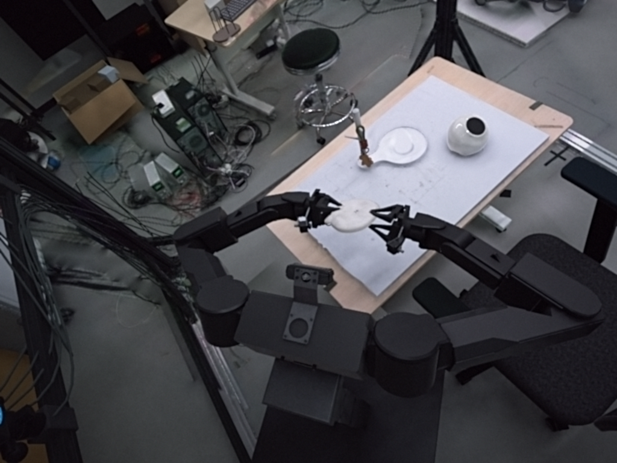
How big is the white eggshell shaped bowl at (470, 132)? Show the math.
Real size ≈ 13.1 cm
Edge pixels: (460, 153), (476, 115)
Size in the image = √((476 − 460)² + (153 − 115)²) = 41 px
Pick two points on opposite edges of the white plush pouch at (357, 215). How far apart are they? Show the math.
Real size ≈ 12.8 cm
Edge pixels: (328, 215), (374, 215)
Size in the image = 374 − 328 = 46 px
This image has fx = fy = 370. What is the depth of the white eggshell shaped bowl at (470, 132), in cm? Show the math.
Distance from the camera = focal length × real size ÷ size in the image = 370 × 13.1 ÷ 41 = 118.2 cm
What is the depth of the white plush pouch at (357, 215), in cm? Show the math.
Distance from the camera = focal length × real size ÷ size in the image = 370 × 12.8 ÷ 46 = 103.0 cm
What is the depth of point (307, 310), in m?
0.748
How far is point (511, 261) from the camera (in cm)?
84.5
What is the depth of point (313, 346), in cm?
71.4
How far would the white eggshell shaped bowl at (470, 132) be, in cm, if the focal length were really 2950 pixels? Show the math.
Distance from the camera = focal length × real size ÷ size in the image = 2950 × 13.1 ÷ 41 = 942.6 cm
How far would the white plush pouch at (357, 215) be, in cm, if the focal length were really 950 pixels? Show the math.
Distance from the camera = focal length × real size ÷ size in the image = 950 × 12.8 ÷ 46 = 264.3 cm
